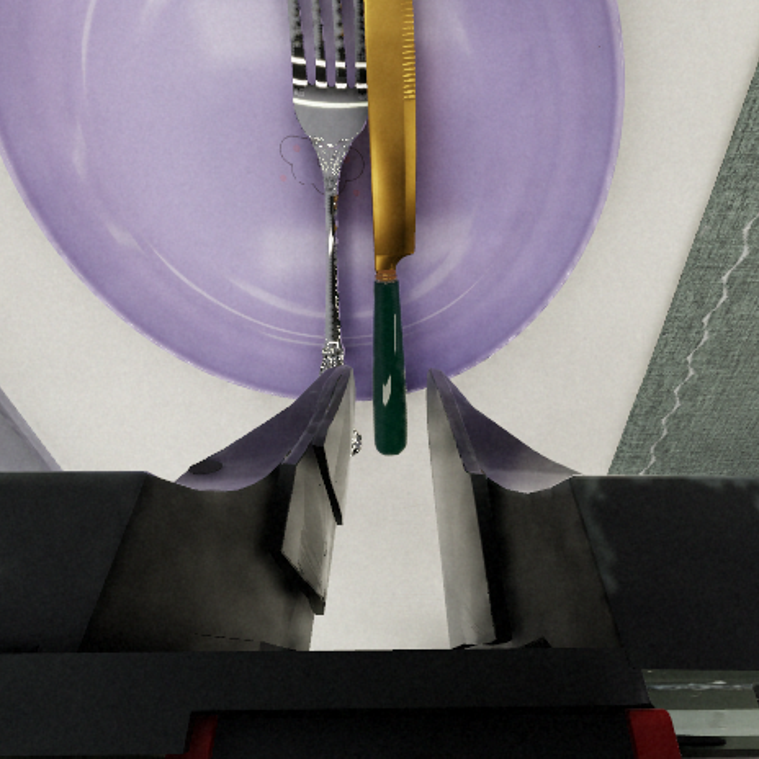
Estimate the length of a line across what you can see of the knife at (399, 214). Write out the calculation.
Real size ≈ 1.5 cm
Opposite edges: (373, 215), (415, 214)
Apparent size = √((415 - 373)² + (215 - 214)²) = 42 px
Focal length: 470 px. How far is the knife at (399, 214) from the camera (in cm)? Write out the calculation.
Depth = focal length × real size / apparent size = 470 × 1.5 / 42 = 16.8 cm
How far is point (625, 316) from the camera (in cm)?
22.1
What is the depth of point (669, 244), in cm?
19.9
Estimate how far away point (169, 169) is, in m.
0.176
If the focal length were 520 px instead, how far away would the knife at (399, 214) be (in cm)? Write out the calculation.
Depth = focal length × real size / apparent size = 520 × 1.5 / 42 = 18.6 cm
